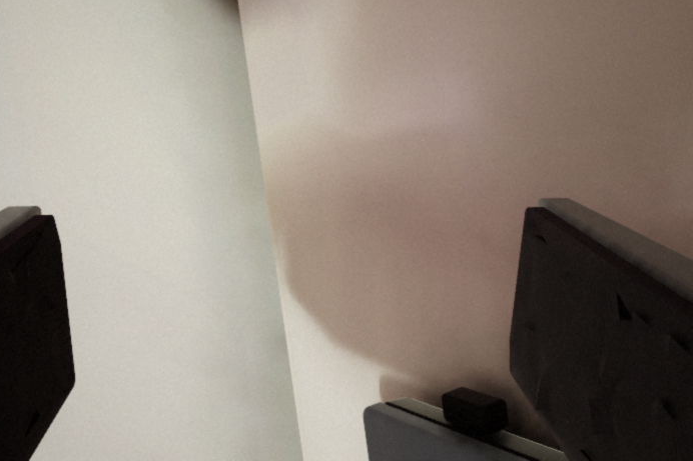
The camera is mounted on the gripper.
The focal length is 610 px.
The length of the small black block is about 1.7 cm.
